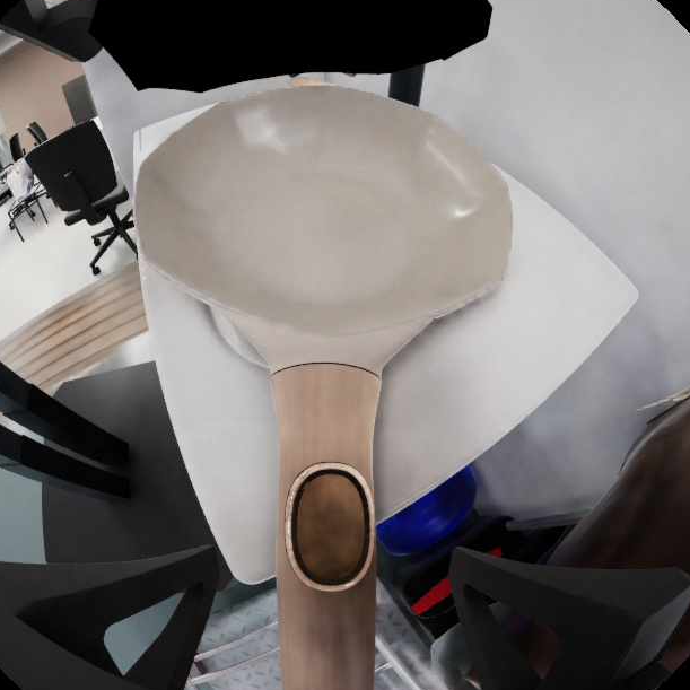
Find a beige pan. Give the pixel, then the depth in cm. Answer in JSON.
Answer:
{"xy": [329, 290], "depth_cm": 26.7}

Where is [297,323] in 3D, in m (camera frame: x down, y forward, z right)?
(-0.016, 0.233, -0.035)

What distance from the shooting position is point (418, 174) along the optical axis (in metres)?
0.313

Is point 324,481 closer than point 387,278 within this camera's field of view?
Yes

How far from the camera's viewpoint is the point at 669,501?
0.121m

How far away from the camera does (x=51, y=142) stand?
0.863 m

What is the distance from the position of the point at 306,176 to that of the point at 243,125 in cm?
9.4

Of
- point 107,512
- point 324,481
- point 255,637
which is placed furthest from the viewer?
point 107,512

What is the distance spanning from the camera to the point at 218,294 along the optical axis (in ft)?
0.732

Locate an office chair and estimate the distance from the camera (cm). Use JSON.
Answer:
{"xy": [79, 157], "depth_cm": 104.1}

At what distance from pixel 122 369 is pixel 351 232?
2.665 ft

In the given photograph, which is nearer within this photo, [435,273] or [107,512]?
[435,273]

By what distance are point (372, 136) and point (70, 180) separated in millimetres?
1740

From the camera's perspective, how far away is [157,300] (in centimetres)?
20.9

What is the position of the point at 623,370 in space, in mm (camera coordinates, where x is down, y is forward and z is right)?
(33, 301, 353)

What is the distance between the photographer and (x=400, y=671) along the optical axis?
15.24 inches

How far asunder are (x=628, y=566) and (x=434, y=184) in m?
0.370

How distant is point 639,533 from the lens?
4.90 inches

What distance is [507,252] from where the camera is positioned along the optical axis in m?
0.198
